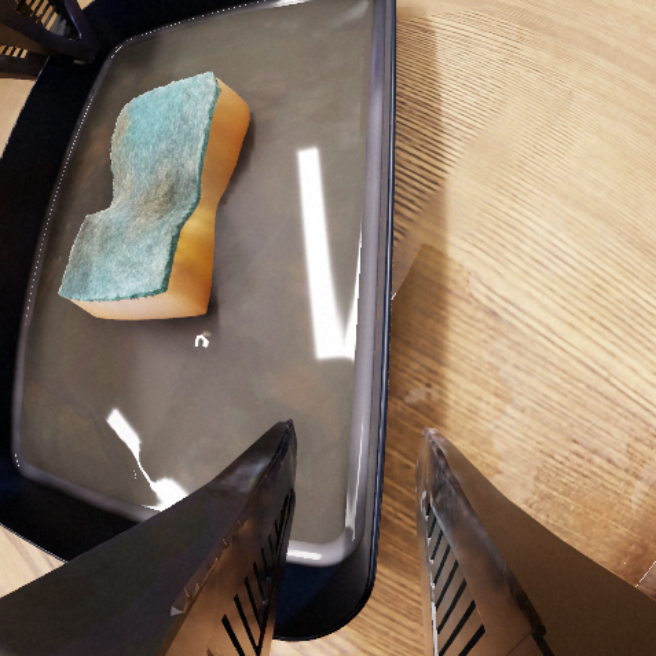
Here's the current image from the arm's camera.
Query: Which object, the surface at 300,252 or the surface at 444,516, has more distance to the camera?
Result: The surface at 300,252
Query: Which object, the surface at 550,502 or the surface at 228,116, has more distance to the camera?
Result: The surface at 228,116
Query: How far away does the surface at 505,422 sit from the point where this was shot? Answer in cm. No need to be exact.
Result: Approx. 12 cm
Query: How far does the camera sit from the surface at 182,138? Answer in cm. No need to be exact.
Result: Approx. 14 cm
Query: I want to know how far the surface at 172,129 is from the camera. Answer in cm. No need to be exact.
Result: Approx. 14 cm
Query: The surface at 505,422 to the surface at 172,129, how far? Answer in cm. No need to be exact.
Result: Approx. 16 cm
Query: Could you tell me how far apart the surface at 444,516 and the surface at 550,502 really are? Answer in cm. No need to be exact.
Result: Approx. 8 cm
